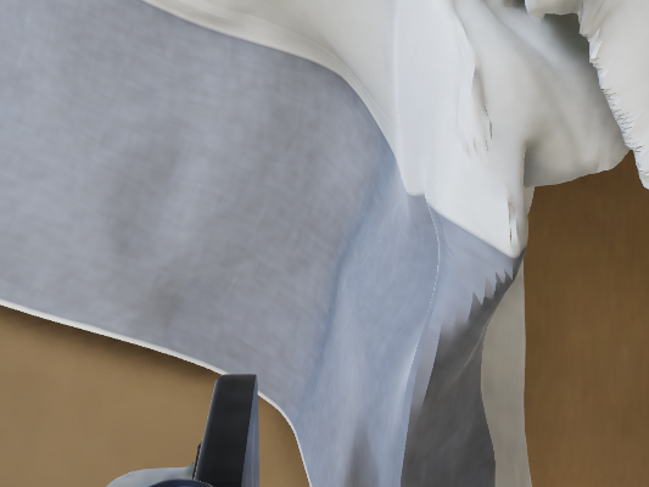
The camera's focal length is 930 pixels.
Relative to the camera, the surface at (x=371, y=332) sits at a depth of 182 mm.
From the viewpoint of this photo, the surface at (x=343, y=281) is 221 mm away.
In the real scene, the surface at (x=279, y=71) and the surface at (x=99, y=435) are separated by 96 mm, point to point.
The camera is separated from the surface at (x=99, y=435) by 220 mm.
